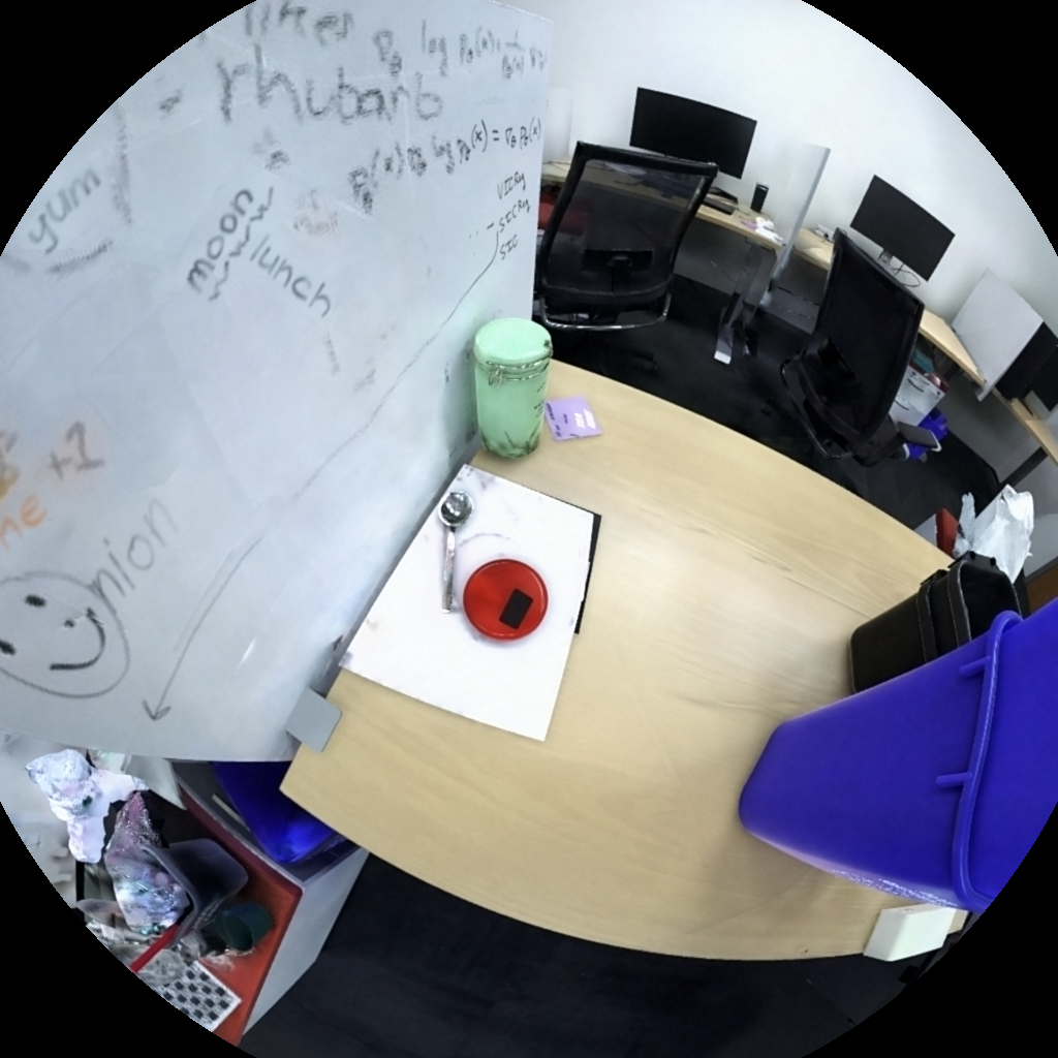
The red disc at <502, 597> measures ninety-one millimetres across.
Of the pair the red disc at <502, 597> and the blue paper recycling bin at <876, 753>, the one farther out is the red disc.
